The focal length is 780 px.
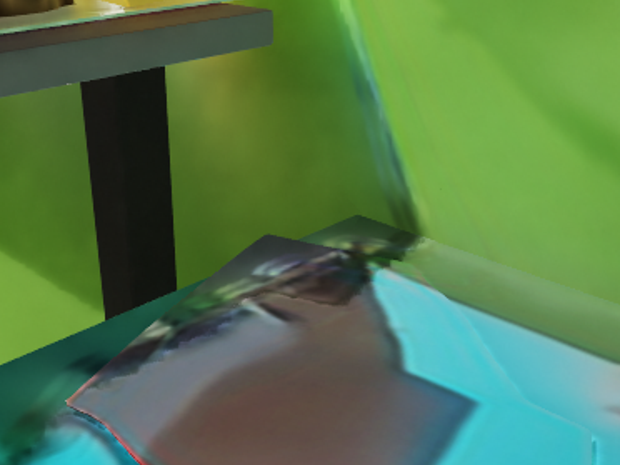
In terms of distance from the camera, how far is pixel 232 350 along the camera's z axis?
330 millimetres

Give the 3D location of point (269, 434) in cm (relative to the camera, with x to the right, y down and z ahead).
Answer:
(-1.5, 7.4, 27.9)

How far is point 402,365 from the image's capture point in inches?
12.75

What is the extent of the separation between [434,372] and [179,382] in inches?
4.11

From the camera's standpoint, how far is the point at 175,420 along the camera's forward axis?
28.4 cm

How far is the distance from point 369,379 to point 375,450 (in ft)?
0.15

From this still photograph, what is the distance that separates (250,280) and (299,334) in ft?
0.18

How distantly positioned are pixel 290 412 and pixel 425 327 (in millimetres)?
89

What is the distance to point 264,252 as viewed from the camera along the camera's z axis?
0.42 metres

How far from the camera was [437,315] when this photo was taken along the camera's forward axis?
36.4 centimetres

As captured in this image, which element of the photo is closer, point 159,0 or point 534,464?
point 534,464

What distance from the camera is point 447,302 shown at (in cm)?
37.6

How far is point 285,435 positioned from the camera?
0.914 feet

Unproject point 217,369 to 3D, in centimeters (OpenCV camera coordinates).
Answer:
(-3.8, 5.7, 31.6)

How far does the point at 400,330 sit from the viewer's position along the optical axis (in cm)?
35.0

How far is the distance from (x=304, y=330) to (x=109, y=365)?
88mm

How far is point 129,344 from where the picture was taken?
33.1cm

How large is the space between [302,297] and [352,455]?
117mm

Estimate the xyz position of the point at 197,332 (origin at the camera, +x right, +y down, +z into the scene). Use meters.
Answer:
(-0.050, 0.045, 0.342)
